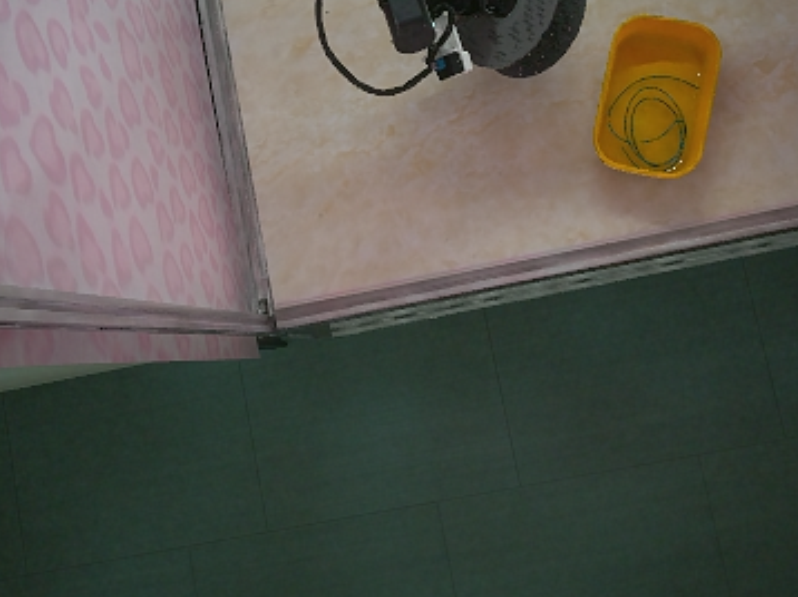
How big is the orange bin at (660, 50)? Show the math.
True size: about 24.1 cm
Edge pixels: (641, 173), (672, 17)
Size in the image = sqrt((672 - 641)^2 + (173 - 17)^2) = 159 px
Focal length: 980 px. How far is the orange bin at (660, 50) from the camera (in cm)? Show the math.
Distance = focal length * true size / size in the image = 980 * 24.1 / 159 = 148.5 cm
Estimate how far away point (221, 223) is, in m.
1.591
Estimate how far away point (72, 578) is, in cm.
233.4
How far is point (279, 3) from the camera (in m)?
1.633
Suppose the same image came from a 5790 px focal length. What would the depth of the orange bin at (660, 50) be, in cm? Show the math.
Distance = focal length * true size / size in the image = 5790 * 24.1 / 159 = 877.6 cm
